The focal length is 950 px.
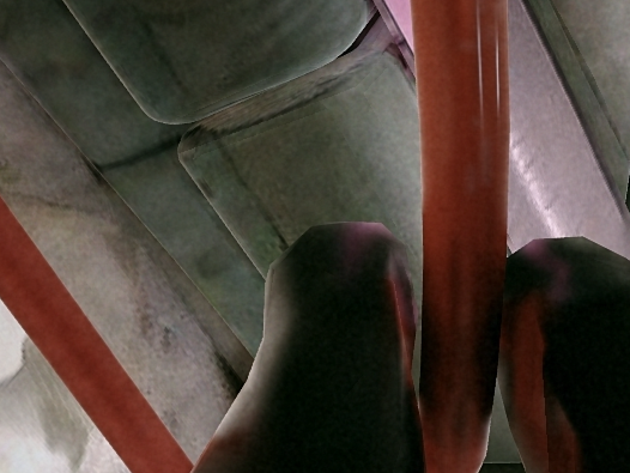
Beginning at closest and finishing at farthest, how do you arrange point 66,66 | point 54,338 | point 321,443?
point 321,443, point 54,338, point 66,66

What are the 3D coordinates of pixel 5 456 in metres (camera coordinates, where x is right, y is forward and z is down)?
(-0.300, 0.920, 0.213)

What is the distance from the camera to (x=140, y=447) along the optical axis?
0.389 ft

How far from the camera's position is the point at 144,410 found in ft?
0.39

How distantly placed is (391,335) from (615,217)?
122.6 cm

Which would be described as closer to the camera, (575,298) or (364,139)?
(575,298)

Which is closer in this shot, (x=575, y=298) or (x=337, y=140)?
(x=575, y=298)

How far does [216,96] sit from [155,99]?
0.07m

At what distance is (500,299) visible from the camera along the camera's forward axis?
90 mm

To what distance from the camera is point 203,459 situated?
71 mm

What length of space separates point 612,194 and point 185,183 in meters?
0.57

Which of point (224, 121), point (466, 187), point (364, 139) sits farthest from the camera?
point (224, 121)

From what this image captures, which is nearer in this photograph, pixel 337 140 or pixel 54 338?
pixel 54 338

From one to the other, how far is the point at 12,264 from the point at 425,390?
0.166ft

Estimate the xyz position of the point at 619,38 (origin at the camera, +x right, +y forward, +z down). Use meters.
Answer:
(0.420, 1.309, -0.272)

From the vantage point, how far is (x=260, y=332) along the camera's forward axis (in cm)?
117.2

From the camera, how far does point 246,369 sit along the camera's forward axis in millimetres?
1248

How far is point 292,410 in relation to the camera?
0.211ft

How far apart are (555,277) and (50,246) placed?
1.01 meters

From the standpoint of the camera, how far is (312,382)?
6.7cm

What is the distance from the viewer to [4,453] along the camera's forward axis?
92.0 centimetres

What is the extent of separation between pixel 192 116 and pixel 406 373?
891 mm

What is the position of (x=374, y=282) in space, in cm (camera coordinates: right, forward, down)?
(0.5, 7.7, 0.4)
